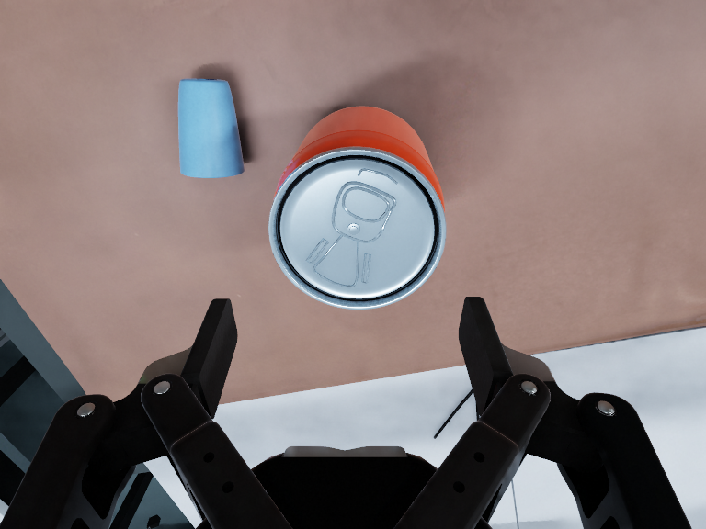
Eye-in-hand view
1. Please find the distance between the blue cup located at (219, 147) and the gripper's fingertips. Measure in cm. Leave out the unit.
40.1
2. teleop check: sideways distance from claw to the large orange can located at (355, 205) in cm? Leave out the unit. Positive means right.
+0.4
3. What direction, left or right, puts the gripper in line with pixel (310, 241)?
left
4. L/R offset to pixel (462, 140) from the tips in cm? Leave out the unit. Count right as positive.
+14.6
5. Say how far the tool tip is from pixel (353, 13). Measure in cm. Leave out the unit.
43.8
